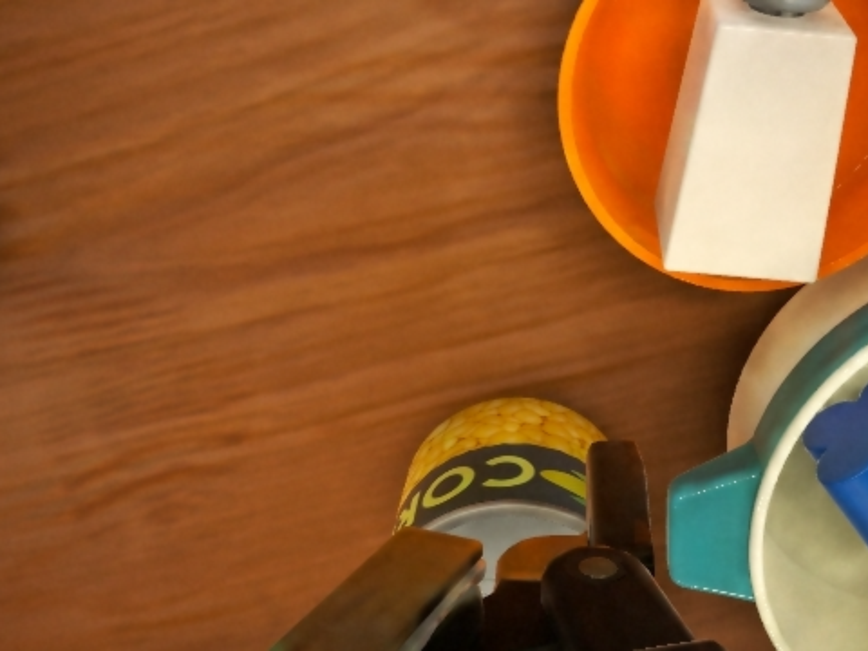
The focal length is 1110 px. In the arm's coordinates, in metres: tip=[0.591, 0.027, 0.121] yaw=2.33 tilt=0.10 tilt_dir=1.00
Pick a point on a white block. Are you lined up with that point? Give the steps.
White block: pixel (771, 56)
Going straight down, the gripper lands at: (684, 280)
Gap right in the image ≈ 0.013 m
Gap up in the image ≈ 0.054 m
Image right, in the arm's axes = (cos(yaw), sin(yaw)) = (cos(2.33), sin(2.33)) = (-0.688, 0.725)
Image up, in the arm's axes = (-sin(yaw), cos(yaw)) = (-0.725, -0.688)
Move = gap right × image right + gap up × image up = 0.013 × (-0.688, 0.725) + 0.054 × (-0.725, -0.688) = (-0.048, -0.028) m
New position = tip + move = (0.591, 0.027) + (-0.048, -0.028) = (0.543, -0.001) m
Distance to move = √((-0.048)² + (-0.028)²) = 0.056 m
Lined up (within 0.02 m)? 0.056 ≥ 0.02, so no
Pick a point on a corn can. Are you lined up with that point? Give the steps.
Corn can: pixel (478, 436)
Going straight down, the gripper lands at: (684, 280)
Gap right in the image ≈ -0.050 m
Gap up in the image ≈ -0.045 m
Image right, in the arm's axes = (cos(yaw), sin(yaw)) = (cos(2.33), sin(2.33)) = (-0.688, 0.725)
Image up, in the arm's axes = (-sin(yaw), cos(yaw)) = (-0.725, -0.688)
Move = gap right × image right + gap up × image up = -0.050 × (-0.688, 0.725) + (-0.045) × (-0.725, -0.688) = (0.067, -0.005) m
New position = tip + move = (0.591, 0.027) + (0.067, -0.005) = (0.658, 0.022) m
Distance to move = √(0.067² + (-0.005)²) = 0.067 m
Lined up (within 0.02 m)? 0.067 ≥ 0.02, so no
